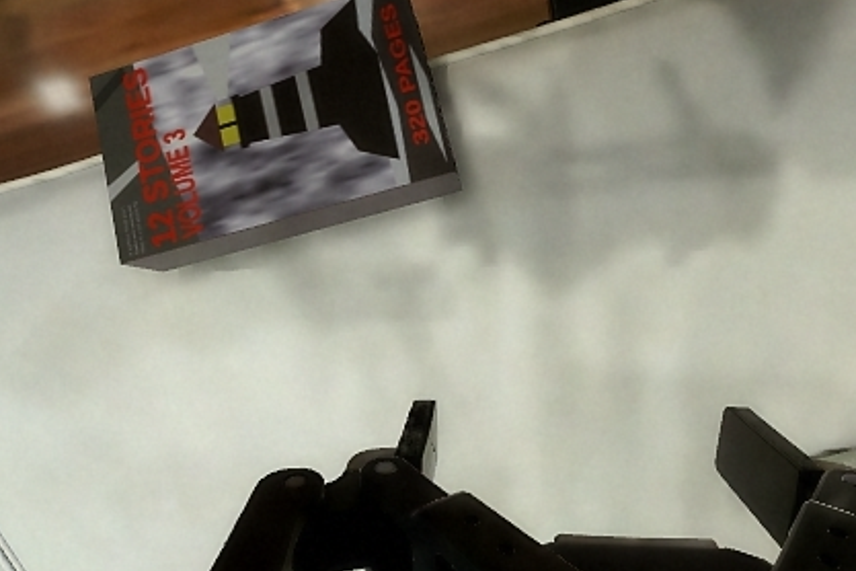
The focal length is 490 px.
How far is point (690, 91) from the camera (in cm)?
24.8
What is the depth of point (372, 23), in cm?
24.0
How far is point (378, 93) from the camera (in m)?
0.235
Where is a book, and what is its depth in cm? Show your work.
Location: (206, 159)
Edge pixels: (105, 173), (433, 84)
Apparent size = sqrt((433 - 105)^2 + (173 - 84)^2) = 340 px
Physical size ≈ 17.1 cm
Distance from the camera = focal length * physical size / apparent size = 490 * 17.1 / 340 = 24.6 cm
